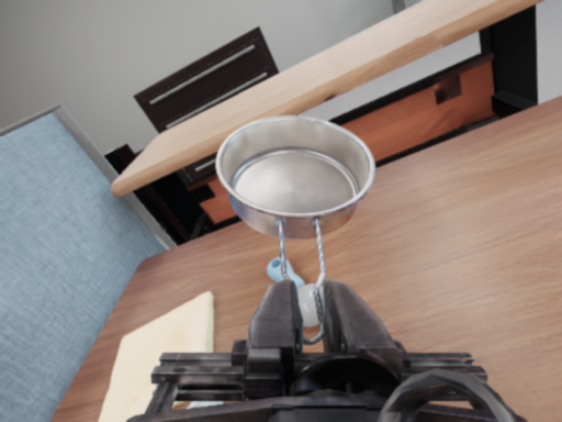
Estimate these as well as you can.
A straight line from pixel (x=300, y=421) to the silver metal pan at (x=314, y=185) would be 16.4 cm long.
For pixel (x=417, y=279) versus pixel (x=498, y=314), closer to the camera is pixel (x=498, y=314).
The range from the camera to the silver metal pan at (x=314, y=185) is 22.1 cm.
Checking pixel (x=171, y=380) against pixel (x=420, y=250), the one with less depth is pixel (x=171, y=380).
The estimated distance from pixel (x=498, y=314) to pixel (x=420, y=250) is 7.5 cm.
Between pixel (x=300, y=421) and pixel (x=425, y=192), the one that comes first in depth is pixel (x=300, y=421).
